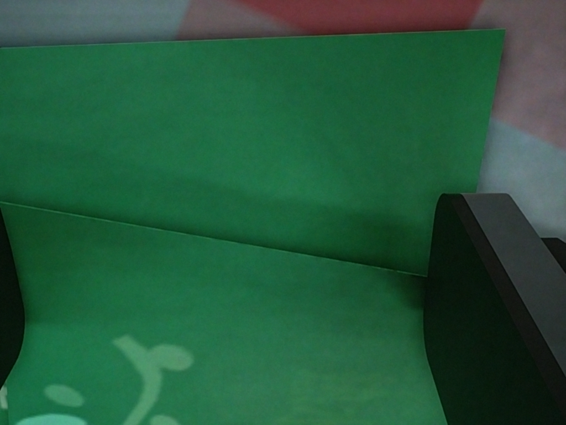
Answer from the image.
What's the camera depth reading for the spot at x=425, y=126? About 85 millimeters.
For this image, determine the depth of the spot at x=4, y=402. Somewhere near 100 millimeters.
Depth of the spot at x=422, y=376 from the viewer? It's about 92 millimeters away.
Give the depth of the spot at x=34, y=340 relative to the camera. I'd estimate 88 millimeters.
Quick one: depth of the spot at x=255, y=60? The camera is 80 millimeters from the spot at x=255, y=60.
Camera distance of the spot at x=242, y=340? 88 millimeters.
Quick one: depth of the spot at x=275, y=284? It's roughly 83 millimeters from the lens.
